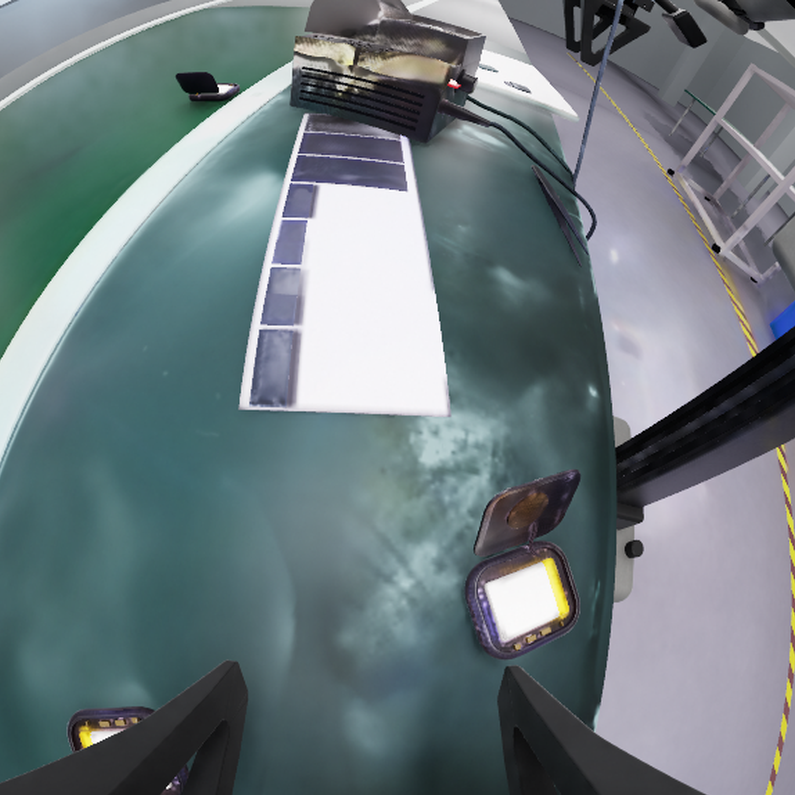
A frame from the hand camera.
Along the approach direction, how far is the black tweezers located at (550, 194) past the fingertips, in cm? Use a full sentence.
The approach-axis offset between the TCP and the black tweezers located at (550, 194) is 26.0 cm.
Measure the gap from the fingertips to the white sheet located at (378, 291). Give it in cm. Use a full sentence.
The gap between the jaw tips and the white sheet located at (378, 291) is about 18.1 cm.
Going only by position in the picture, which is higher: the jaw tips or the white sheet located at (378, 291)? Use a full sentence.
The white sheet located at (378, 291) is higher in the picture.
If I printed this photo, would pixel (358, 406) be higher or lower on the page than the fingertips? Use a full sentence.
In the photo, pixel (358, 406) appears higher than the fingertips.
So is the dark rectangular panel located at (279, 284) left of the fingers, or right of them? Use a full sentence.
Relative to the end effector, the dark rectangular panel located at (279, 284) falls on the left.
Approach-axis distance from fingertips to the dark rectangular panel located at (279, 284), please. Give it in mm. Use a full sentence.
Along the tool axis, the dark rectangular panel located at (279, 284) sits beyond the tool tip by 144 mm.
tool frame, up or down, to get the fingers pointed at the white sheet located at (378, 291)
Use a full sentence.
In the gripper frame, the vertical direction toward the white sheet located at (378, 291) is up.
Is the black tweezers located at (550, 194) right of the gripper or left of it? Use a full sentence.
The lateral correction needed for the black tweezers located at (550, 194) is to the right.
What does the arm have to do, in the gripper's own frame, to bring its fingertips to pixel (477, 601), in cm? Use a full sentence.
In the end effector's own frame, reaching pixel (477, 601) takes a move of 3.8 cm to the right, 2.0 cm down and 5.6 cm forward.
